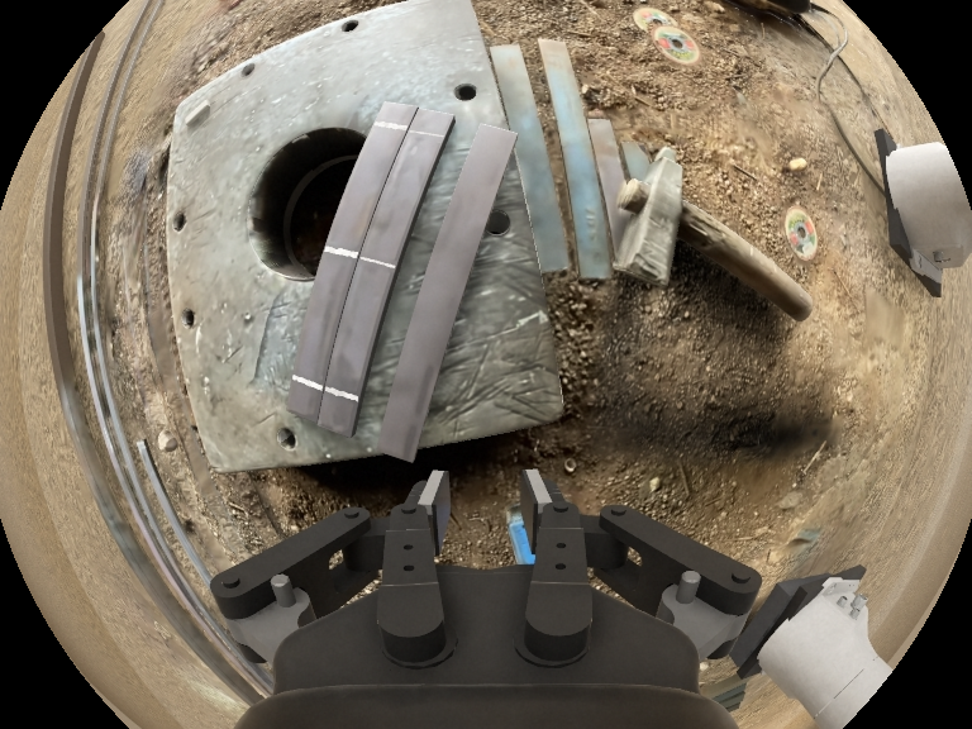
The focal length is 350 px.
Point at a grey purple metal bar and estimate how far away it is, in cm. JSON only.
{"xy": [482, 174], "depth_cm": 18.5}
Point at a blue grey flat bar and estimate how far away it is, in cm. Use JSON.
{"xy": [585, 247], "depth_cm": 25.8}
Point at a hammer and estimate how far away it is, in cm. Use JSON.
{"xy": [646, 230], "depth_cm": 22.8}
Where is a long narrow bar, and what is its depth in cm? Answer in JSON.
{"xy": [132, 543], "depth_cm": 32.1}
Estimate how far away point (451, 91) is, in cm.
18.5
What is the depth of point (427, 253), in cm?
20.0
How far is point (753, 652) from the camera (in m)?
0.263
